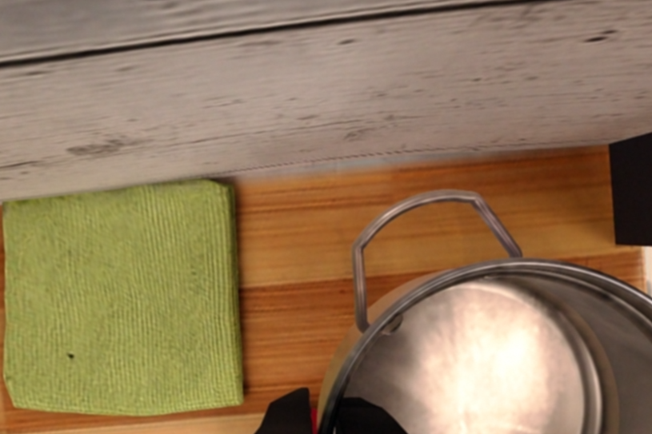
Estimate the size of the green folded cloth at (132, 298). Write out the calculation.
Real size: about 10.6 cm
Endpoints: (4, 304), (238, 294)
Apparent size = sqrt((238 - 4)^2 + (304 - 294)^2) = 234 px
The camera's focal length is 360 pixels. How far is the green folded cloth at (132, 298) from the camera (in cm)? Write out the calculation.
Distance = focal length * real size / apparent size = 360 * 10.6 / 234 = 16.3 cm
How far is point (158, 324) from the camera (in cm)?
16.3
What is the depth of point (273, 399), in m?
0.173
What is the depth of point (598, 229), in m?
0.168
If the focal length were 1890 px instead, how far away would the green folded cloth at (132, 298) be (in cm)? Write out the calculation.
Distance = focal length * real size / apparent size = 1890 * 10.6 / 234 = 85.6 cm
